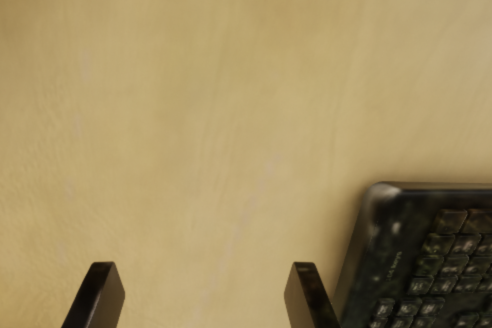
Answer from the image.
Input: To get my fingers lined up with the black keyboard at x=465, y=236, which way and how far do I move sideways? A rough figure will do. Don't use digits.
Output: Eighteen centimetres to the right.
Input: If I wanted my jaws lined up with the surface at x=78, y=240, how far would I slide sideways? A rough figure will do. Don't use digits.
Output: Eleven centimetres to the left.
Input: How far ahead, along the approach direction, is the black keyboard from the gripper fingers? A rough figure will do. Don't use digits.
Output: Six centimetres.
